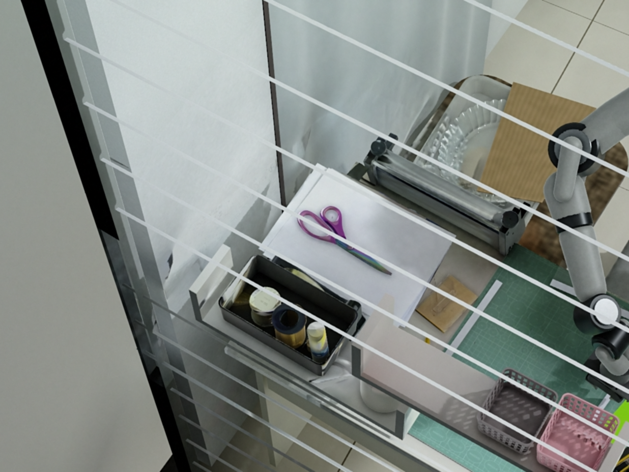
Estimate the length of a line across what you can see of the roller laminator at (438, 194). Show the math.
Real size ≈ 34.1 cm
Endpoints: (365, 157), (521, 236)
Size in the image = sqrt((521 - 365)^2 + (236 - 157)^2) = 175 px
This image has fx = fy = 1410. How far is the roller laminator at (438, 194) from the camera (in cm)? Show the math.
Distance = focal length * real size / size in the image = 1410 * 34.1 / 175 = 274.7 cm
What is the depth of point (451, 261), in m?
2.746
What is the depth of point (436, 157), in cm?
344.9
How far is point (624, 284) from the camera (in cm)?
335.3
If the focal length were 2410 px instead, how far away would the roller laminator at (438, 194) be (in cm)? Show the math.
Distance = focal length * real size / size in the image = 2410 * 34.1 / 175 = 469.6 cm
